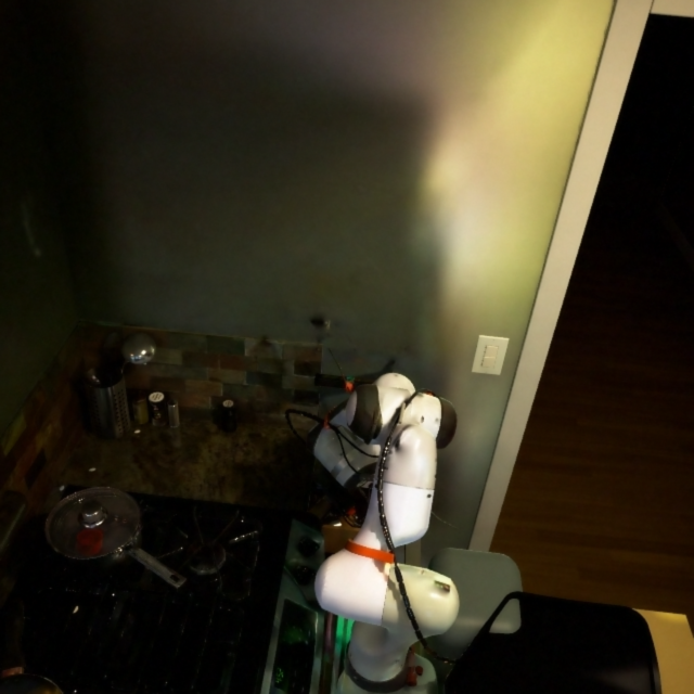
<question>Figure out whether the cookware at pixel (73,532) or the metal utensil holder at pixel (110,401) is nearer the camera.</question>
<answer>The cookware</answer>
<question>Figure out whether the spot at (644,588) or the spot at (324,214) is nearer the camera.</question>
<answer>The spot at (324,214)</answer>
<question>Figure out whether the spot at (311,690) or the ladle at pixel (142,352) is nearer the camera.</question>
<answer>The spot at (311,690)</answer>
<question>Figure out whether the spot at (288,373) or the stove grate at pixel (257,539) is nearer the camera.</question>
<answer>The stove grate at pixel (257,539)</answer>
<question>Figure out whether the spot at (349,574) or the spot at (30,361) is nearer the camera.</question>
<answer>The spot at (349,574)</answer>
